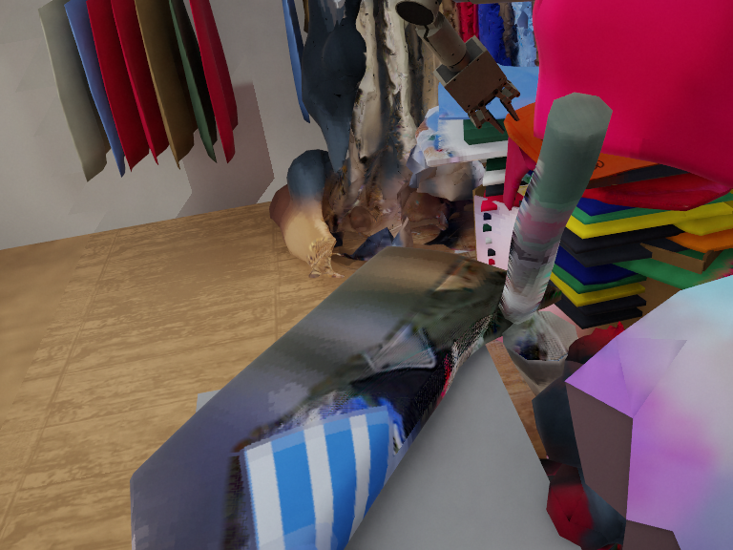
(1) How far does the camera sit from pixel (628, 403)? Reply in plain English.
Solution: Somewhere near 41.2 cm.
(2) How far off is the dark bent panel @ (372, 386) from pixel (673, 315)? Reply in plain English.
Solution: About 39.9 cm, straight-line.
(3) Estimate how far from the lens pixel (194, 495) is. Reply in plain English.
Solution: 65.8 cm.
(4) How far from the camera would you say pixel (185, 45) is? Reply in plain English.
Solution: Estimated at 165.8 cm.
